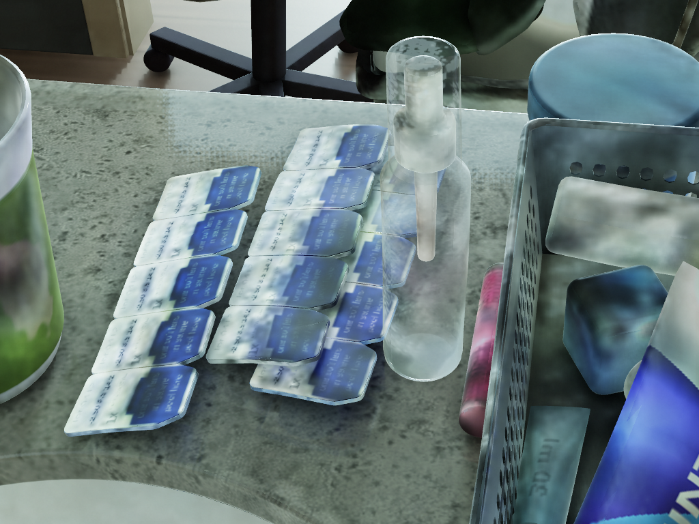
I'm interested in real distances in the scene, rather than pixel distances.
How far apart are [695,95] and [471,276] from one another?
11.2cm

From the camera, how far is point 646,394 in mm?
392

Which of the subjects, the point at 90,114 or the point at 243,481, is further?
the point at 90,114

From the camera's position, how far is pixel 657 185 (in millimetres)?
473

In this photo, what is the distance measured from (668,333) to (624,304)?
0.080 feet

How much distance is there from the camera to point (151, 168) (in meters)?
0.556

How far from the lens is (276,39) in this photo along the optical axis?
193.2 centimetres

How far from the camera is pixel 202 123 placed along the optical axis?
580 mm

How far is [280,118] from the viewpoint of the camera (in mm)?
580

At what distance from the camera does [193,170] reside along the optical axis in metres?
0.553

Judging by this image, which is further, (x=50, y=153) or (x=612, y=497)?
(x=50, y=153)

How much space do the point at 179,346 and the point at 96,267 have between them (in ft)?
0.252

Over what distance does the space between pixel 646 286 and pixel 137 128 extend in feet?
0.845

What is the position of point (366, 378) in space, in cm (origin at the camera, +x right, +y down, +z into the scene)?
(0.6, 4.0, 43.4)

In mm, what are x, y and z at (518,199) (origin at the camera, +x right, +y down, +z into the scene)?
(59, -22, 434)

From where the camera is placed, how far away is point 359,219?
492 millimetres
